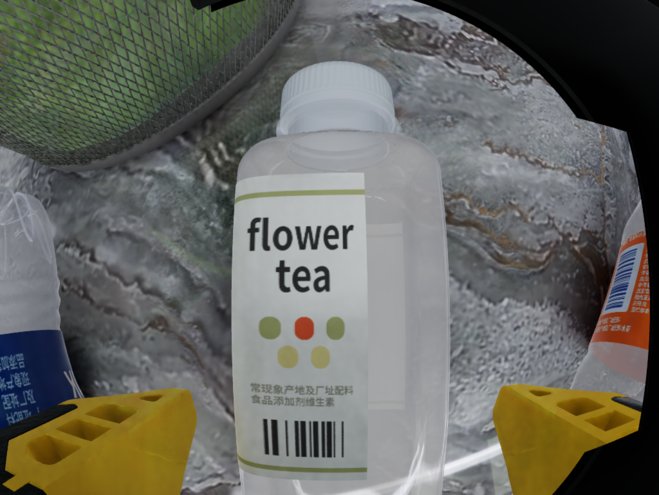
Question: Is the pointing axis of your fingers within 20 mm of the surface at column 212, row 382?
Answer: no

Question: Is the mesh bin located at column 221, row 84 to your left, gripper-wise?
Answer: yes

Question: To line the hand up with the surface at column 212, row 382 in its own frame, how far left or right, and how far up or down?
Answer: left by 54 mm, down by 20 mm

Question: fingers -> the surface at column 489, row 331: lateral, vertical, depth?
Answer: right by 62 mm, up by 0 mm, forward by 40 mm

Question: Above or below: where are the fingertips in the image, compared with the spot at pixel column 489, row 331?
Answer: below

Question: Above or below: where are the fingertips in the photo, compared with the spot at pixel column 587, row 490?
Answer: above

